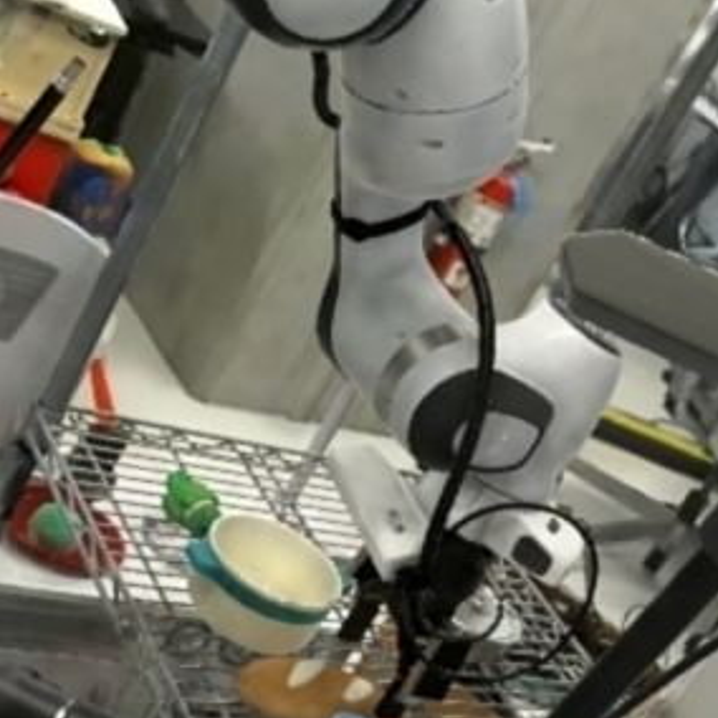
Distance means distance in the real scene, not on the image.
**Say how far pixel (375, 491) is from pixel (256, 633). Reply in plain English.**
Going straight from pixel (375, 491) to pixel (256, 633) covers 0.7ft.

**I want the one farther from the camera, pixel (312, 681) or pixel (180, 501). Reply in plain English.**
Between pixel (180, 501) and pixel (312, 681), the one that lies farther from the camera is pixel (180, 501).

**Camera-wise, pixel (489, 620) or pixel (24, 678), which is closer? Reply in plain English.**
Of pixel (489, 620) and pixel (24, 678), the one in front from the camera's view is pixel (24, 678).

